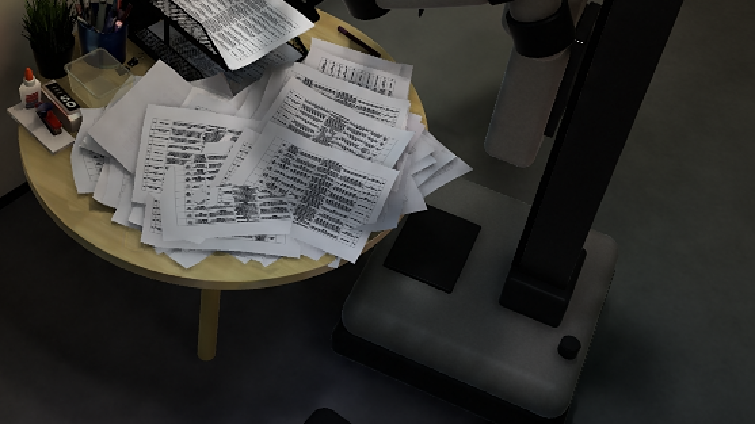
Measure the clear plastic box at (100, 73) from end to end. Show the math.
Physical size ≈ 10.1 cm
Opposite edges: (78, 96), (115, 59)
Size in the image = √((115 - 78)² + (96 - 59)²) = 52 px
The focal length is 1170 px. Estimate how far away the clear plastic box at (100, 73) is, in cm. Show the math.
Depth = focal length × physical size / size in the image = 1170 × 10.1 / 52 = 227.2 cm
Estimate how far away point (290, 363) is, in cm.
241.2
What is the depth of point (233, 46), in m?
2.224
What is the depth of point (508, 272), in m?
2.291
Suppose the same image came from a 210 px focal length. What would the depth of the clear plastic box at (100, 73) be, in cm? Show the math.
Depth = focal length × physical size / size in the image = 210 × 10.1 / 52 = 40.8 cm
